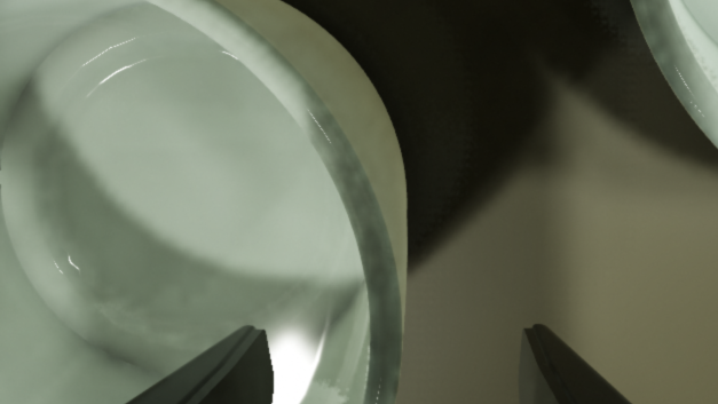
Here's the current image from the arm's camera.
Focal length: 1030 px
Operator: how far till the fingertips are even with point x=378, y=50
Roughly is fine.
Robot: Roughly 3 inches.
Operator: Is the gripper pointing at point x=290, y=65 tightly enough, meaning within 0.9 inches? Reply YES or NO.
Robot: NO.
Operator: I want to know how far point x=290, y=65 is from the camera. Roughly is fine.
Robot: Roughly 4 inches.
